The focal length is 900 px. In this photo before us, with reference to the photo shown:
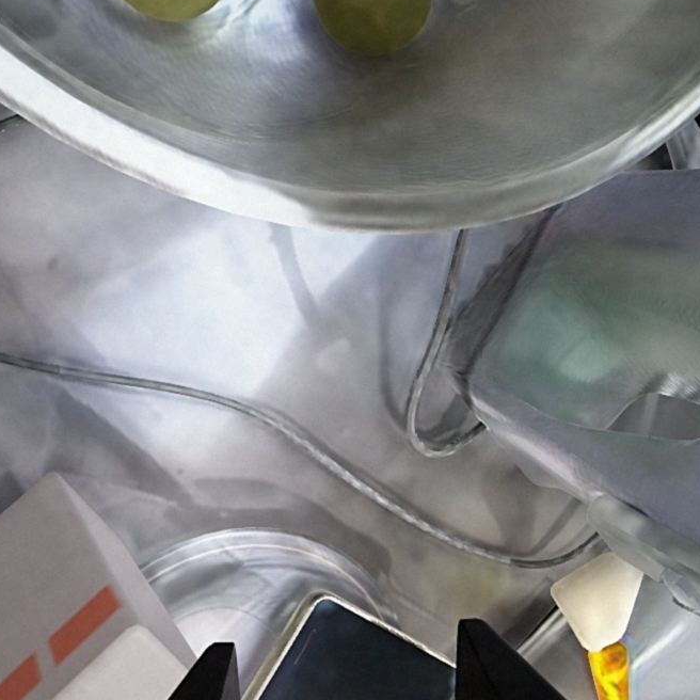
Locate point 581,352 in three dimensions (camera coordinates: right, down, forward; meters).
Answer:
(0.096, 0.001, 0.378)

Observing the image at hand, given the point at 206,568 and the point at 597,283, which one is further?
the point at 597,283

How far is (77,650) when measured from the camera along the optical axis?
0.20m

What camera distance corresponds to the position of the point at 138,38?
0.823 feet

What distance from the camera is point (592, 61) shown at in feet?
0.75

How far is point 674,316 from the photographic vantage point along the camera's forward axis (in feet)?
1.00

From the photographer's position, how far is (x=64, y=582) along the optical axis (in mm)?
230

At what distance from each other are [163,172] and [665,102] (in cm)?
11.4

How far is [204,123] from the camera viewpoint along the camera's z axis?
0.821ft

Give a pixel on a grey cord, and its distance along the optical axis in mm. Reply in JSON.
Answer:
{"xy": [183, 391], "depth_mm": 329}

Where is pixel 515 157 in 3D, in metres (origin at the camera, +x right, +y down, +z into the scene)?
(0.036, -0.042, 0.200)

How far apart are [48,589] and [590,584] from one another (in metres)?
0.22

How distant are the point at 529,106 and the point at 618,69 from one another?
0.02 metres

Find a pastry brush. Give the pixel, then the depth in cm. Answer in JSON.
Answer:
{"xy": [605, 590], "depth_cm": 36.6}

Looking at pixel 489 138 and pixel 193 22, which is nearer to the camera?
pixel 489 138

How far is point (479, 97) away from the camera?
244mm

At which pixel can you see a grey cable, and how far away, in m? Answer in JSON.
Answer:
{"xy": [428, 355], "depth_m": 0.351}

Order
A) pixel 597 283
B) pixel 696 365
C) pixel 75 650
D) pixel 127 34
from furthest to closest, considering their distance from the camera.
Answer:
pixel 597 283 > pixel 696 365 > pixel 127 34 > pixel 75 650

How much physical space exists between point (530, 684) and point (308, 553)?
24.8cm

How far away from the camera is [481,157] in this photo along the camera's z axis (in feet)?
0.67
